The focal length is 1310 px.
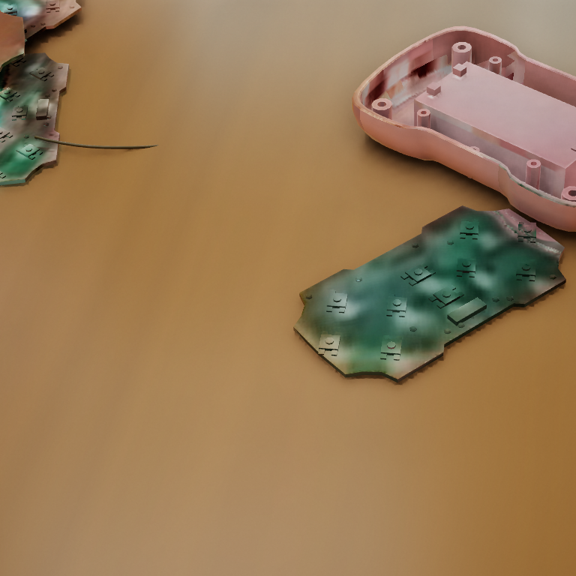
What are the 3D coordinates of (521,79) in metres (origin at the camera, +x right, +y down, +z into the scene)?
(0.070, -0.063, 0.394)

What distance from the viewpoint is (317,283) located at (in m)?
0.34

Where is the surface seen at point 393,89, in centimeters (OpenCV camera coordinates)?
(3.2, -6.0, 39.7)

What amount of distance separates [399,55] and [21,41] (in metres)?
0.12

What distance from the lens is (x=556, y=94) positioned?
15.24 inches

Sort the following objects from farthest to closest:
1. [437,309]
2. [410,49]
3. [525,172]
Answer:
[410,49] > [525,172] > [437,309]

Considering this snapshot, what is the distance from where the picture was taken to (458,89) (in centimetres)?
38.2

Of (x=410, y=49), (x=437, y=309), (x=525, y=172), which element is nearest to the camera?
(x=437, y=309)

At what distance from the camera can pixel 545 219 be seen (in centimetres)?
34.7

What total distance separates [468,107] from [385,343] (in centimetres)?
8.9

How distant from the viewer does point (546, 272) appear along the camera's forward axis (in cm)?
33.8

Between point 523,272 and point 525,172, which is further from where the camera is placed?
point 525,172

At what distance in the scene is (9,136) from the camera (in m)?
0.40

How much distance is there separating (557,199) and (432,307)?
4.4 cm

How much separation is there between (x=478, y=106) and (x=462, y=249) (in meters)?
0.05

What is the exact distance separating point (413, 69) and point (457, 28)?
1.9 cm

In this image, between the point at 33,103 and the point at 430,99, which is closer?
the point at 430,99

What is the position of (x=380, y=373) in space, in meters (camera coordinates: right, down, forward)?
(0.022, 0.021, 0.316)

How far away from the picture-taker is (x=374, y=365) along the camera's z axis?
317mm

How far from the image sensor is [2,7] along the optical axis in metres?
0.45

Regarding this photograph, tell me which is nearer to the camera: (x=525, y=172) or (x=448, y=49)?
(x=525, y=172)

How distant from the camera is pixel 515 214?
1.170 ft

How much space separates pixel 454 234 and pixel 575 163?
0.04 metres
